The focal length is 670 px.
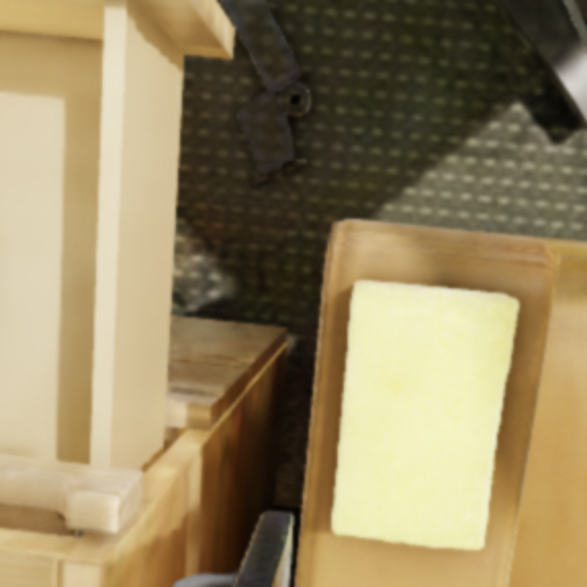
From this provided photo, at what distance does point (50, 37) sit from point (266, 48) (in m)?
0.539

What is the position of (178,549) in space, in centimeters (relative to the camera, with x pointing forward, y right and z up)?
(41.5, -7.2, -16.1)

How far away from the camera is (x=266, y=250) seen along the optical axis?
100.5 cm

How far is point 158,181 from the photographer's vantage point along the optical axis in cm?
42.5

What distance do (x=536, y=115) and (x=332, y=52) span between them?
0.298 metres

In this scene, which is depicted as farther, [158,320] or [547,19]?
[547,19]

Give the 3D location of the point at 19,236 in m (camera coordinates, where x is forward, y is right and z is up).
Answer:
(0.471, -0.182, 0.036)

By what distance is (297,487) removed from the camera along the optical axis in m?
1.027

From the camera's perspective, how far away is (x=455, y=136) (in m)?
0.959

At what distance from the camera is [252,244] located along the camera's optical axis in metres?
1.007

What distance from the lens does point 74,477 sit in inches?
12.71

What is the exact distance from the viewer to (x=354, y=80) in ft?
3.187

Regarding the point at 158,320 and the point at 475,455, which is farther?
the point at 158,320

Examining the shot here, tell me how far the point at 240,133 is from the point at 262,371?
41.7 centimetres

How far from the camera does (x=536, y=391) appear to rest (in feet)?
0.971

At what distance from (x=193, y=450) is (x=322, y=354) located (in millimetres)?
175

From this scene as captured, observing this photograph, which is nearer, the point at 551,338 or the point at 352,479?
the point at 352,479
